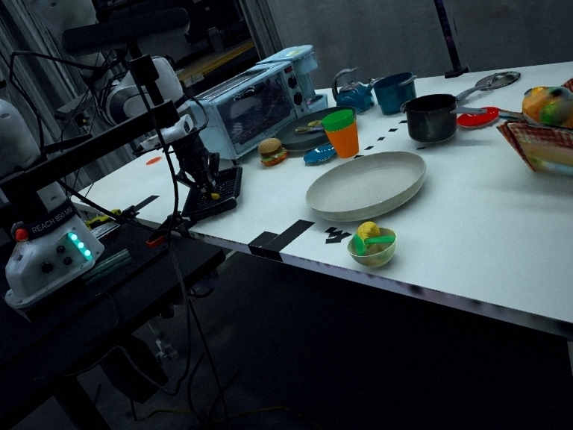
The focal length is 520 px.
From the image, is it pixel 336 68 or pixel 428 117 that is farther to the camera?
pixel 336 68

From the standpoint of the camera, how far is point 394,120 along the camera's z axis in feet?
4.648

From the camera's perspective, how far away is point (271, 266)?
2543mm

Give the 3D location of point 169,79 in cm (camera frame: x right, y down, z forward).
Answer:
(-25.7, -29.8, 115.5)

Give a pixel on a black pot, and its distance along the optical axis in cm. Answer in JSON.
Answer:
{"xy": [431, 128], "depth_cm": 114.7}

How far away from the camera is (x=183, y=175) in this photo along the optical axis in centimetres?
123.2

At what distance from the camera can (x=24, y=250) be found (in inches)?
42.02

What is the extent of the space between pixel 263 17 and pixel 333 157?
54.21 inches

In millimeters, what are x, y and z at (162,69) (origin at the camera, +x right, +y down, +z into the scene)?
(-271, -316, 1144)

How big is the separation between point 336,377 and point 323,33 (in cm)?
140.0

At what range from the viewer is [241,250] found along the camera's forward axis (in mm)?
1116

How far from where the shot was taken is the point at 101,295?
3.439ft

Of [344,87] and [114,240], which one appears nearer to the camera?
[114,240]

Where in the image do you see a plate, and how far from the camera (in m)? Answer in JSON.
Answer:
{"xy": [358, 194], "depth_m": 1.085}

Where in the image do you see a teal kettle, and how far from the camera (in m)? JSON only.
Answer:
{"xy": [355, 100], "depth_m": 1.558}

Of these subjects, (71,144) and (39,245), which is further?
(71,144)

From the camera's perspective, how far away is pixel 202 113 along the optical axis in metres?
1.509

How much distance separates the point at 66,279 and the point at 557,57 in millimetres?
1540

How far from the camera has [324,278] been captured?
229.0 centimetres

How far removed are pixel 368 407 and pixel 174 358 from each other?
0.880 m

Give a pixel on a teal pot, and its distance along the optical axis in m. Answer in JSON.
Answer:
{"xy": [399, 89], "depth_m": 1.423}
